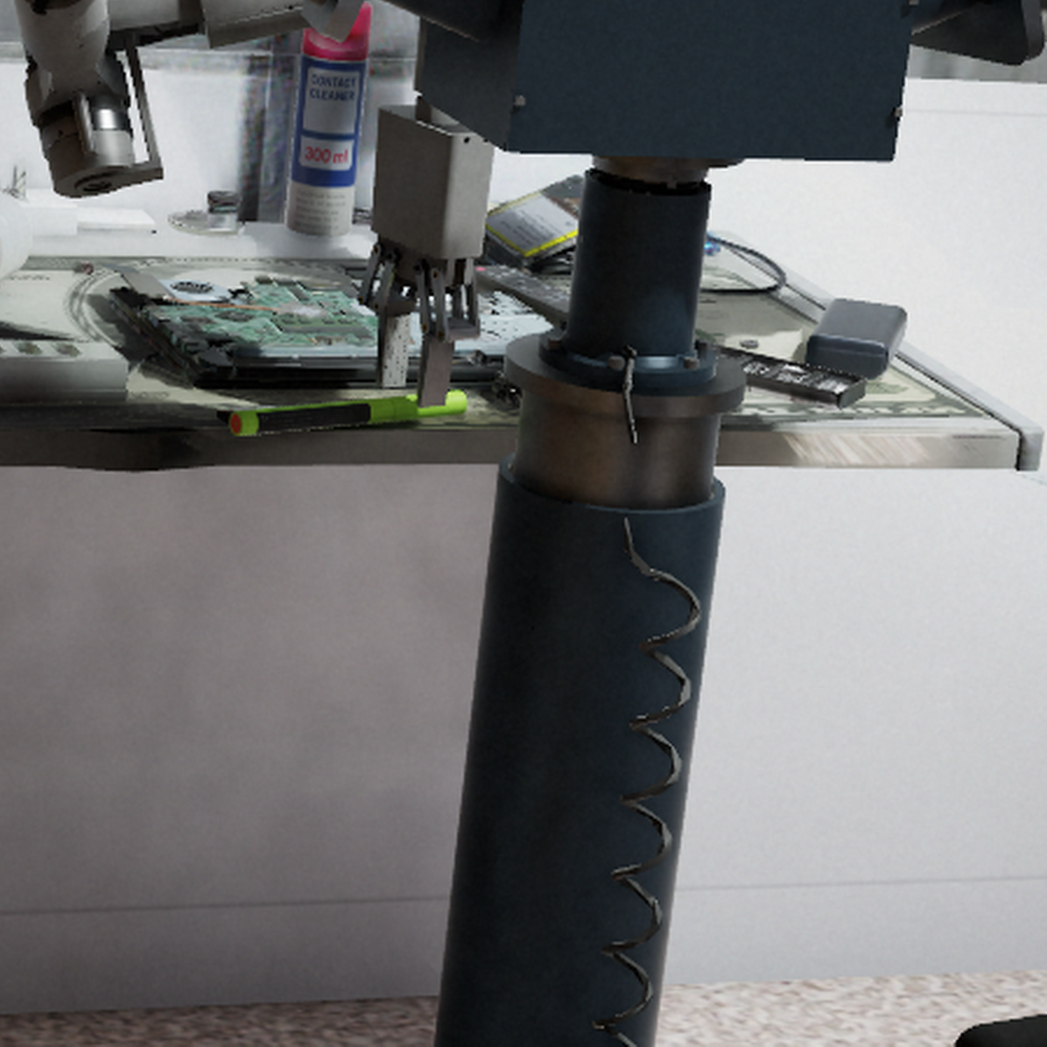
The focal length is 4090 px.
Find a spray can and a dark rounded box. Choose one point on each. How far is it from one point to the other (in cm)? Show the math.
Spray can: pixel (327, 206), depth ~ 357.0 cm
Dark rounded box: pixel (875, 339), depth ~ 329.6 cm
Gap across the image ~ 46.6 cm
Depth gap = 357.0 - 329.6 = 27.4 cm
Distance = sqrt(gap across the image**2 + depth gap**2) = sqrt(46.6**2 + 27.4**2) = 54.1 cm
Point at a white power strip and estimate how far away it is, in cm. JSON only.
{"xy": [96, 364], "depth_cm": 299.1}
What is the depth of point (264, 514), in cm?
369.2
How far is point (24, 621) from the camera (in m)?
3.646
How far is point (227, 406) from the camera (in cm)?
301.8
